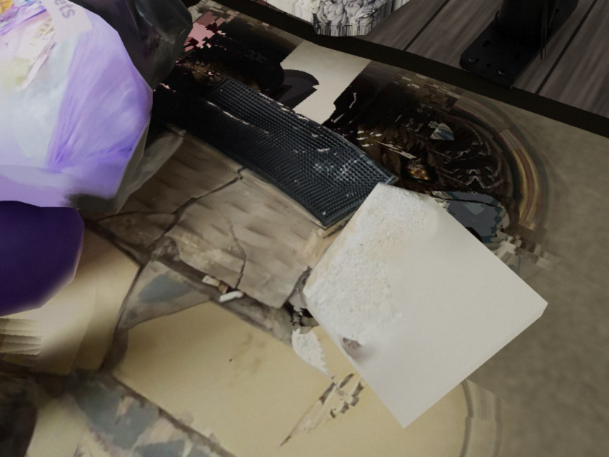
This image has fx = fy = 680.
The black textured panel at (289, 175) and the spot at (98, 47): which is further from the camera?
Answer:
the black textured panel at (289, 175)
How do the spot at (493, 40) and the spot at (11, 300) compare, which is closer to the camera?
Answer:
the spot at (11, 300)
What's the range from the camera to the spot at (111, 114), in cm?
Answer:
approx. 60.7 centimetres
